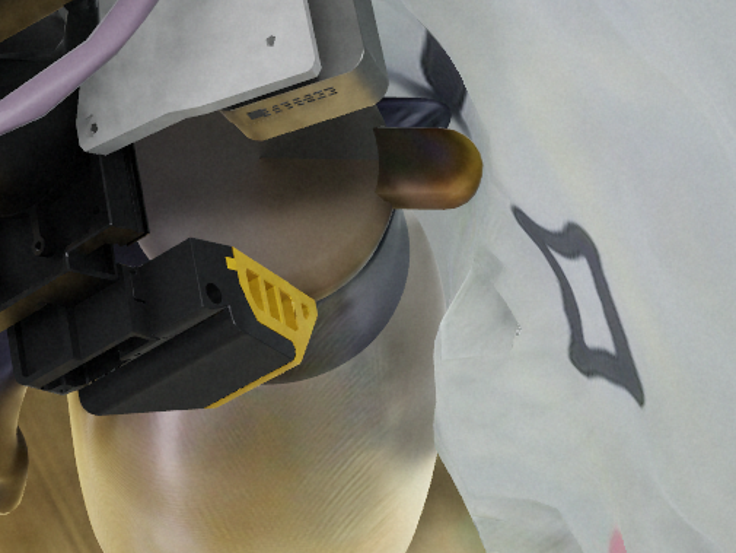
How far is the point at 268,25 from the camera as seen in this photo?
26.15 inches

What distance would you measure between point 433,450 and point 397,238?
135 millimetres

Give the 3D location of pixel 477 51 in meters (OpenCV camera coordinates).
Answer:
(0.029, -0.060, 0.717)

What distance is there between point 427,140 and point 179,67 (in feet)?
0.41

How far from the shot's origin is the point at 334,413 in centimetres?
82.7

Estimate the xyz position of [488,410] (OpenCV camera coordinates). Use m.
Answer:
(0.036, 0.040, 0.810)

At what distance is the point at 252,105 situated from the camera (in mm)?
669

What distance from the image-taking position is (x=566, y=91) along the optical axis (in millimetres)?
679

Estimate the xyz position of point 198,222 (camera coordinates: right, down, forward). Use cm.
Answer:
(-4.8, -1.5, 75.9)

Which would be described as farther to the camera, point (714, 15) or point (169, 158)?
point (169, 158)

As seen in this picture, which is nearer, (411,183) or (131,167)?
(131,167)

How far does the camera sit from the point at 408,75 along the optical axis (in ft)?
2.69

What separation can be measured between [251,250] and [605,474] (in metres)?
0.13

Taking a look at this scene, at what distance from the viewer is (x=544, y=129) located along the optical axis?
27.35 inches

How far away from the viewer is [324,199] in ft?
2.51

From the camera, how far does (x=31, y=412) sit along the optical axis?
1035 millimetres

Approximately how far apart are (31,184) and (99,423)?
19.4 cm

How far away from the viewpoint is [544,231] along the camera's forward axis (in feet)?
2.46

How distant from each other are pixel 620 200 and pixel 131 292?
0.424 feet

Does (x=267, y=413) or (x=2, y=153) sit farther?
(x=267, y=413)

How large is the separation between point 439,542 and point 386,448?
169mm

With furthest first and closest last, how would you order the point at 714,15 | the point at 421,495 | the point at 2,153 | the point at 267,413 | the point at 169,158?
the point at 421,495
the point at 267,413
the point at 169,158
the point at 2,153
the point at 714,15

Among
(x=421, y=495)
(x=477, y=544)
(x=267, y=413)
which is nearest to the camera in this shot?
(x=267, y=413)
